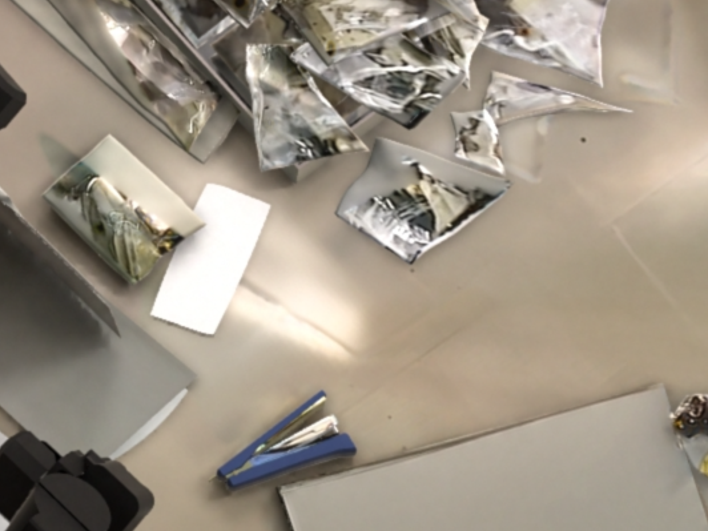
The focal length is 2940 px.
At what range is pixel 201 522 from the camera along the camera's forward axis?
2.488 meters

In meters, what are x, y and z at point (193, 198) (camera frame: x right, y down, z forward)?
(-0.142, -0.059, 2.593)

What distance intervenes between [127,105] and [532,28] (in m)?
0.370

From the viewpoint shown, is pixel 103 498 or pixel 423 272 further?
pixel 423 272

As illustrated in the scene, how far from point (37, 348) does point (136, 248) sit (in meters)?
0.122

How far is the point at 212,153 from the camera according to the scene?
2596 mm

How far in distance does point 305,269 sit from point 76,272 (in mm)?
247

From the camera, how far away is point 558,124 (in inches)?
104.49

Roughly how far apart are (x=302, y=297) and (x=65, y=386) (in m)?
0.223

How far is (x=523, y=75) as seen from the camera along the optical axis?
8.754 ft

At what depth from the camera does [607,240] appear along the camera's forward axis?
8.589 feet

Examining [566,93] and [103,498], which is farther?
[566,93]

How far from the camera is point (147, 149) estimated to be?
8.548 feet

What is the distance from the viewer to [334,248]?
259.0cm

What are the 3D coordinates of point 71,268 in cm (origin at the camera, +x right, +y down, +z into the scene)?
(-23.4, 0.2, 242.6)

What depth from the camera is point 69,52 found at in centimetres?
262.1
